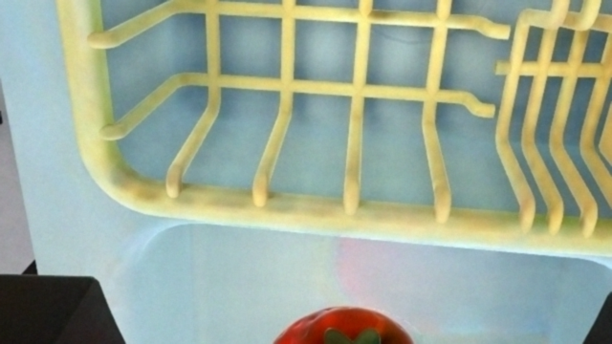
What's the depth to the yellow dish rack at pixel column 229, row 206?
About 16 cm.
So how far away from us is the point at column 539, row 161 in this picture?
About 17 cm.
How far would I have to move to get from the point at column 530, row 10 to the yellow dish rack at pixel column 229, row 206 in a straight line?
About 10 cm.
How far back from the lens is the point at column 340, row 49?
About 20 cm.
Distance to the point at column 364, row 91 exceeds distance to the point at column 530, row 10 by how much?
About 3 cm.
Give the depth of the point at column 282, row 118 relative to the camera.
About 19 cm.
